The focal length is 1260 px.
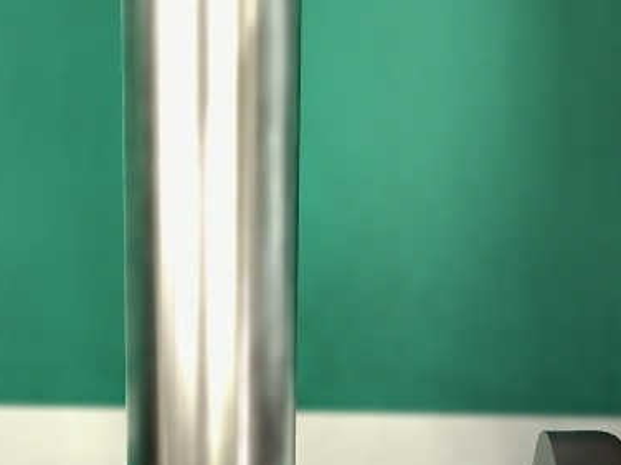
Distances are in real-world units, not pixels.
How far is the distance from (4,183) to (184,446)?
0.09m

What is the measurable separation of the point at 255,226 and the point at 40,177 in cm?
9.0

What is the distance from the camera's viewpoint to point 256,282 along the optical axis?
10.8 cm

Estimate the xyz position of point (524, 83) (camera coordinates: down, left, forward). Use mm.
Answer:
(-22, -32, 187)

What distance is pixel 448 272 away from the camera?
0.19 metres

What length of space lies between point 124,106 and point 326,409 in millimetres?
98

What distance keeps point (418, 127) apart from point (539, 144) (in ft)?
0.06

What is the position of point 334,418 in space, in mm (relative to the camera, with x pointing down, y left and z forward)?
(29, -4, 198)

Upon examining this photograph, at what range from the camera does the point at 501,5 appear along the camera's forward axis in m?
0.18

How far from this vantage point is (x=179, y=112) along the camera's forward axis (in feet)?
0.34

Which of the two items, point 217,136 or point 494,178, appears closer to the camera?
point 217,136

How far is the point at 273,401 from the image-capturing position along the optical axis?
11.2 centimetres

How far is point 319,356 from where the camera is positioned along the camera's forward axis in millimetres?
196

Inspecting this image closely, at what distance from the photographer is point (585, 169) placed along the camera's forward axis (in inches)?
7.48

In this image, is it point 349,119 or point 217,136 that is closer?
point 217,136

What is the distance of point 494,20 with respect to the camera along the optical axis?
0.18 m

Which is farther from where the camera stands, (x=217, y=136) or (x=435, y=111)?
(x=435, y=111)

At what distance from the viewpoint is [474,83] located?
18.7 cm

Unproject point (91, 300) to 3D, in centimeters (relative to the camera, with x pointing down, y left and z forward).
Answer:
(1.1, 3.4, 19.4)

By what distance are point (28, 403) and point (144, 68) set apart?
0.10 metres

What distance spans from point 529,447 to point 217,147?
111mm
